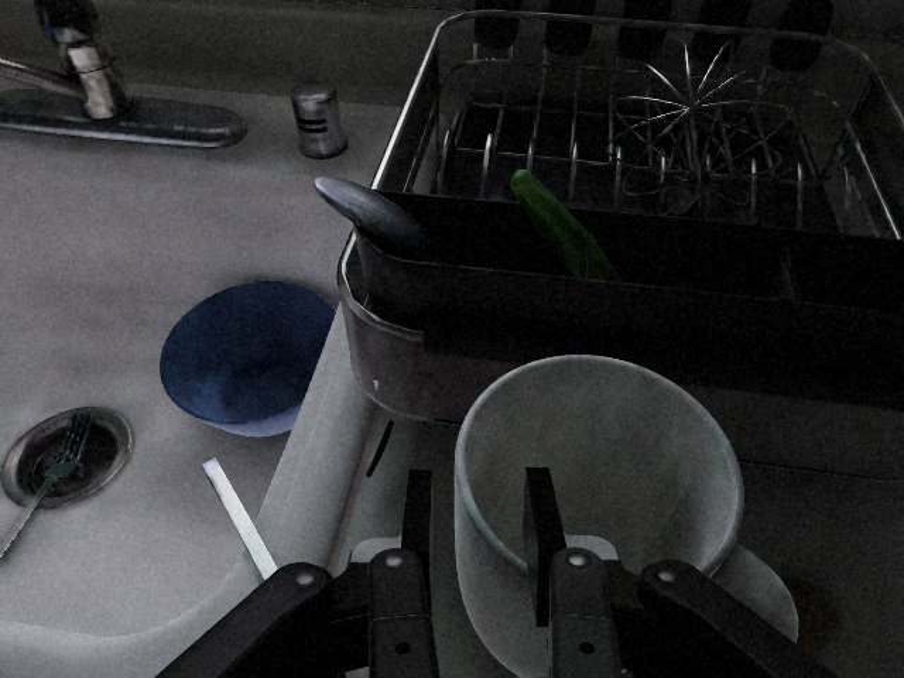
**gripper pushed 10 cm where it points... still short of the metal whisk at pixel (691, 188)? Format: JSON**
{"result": true}

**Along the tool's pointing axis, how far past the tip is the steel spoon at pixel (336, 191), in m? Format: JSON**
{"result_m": 0.128}

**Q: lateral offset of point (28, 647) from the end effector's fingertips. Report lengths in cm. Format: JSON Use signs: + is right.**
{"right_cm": -20.4}

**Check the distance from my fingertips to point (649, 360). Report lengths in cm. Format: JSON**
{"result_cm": 12.5}

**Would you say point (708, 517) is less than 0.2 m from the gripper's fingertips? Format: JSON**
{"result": true}

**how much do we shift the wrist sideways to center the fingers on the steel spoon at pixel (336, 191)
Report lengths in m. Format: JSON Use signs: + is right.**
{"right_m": -0.058}

